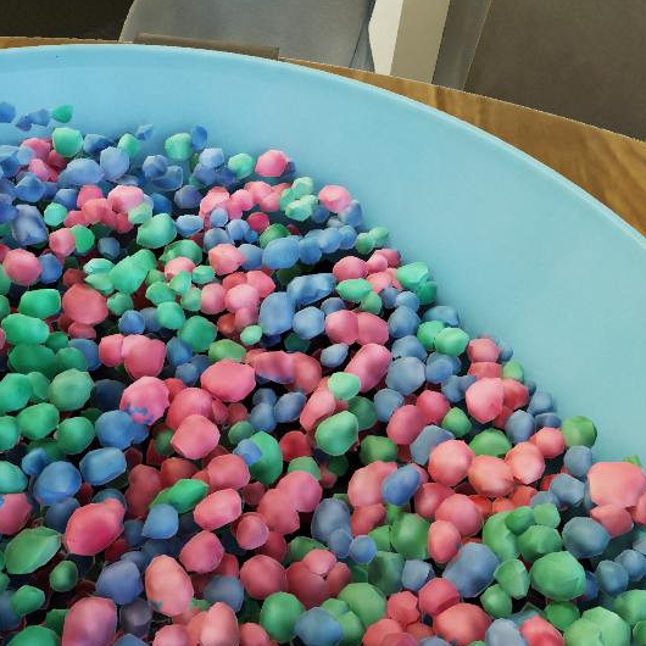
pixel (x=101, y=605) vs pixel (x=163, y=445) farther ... Pixel (x=163, y=445)
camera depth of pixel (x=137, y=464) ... 12.6 cm
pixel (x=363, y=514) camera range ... 12.3 cm
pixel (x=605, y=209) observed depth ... 12.1 cm
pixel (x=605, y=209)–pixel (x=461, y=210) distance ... 2.4 cm
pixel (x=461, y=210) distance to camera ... 13.5 cm
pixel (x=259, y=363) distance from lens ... 13.0 cm
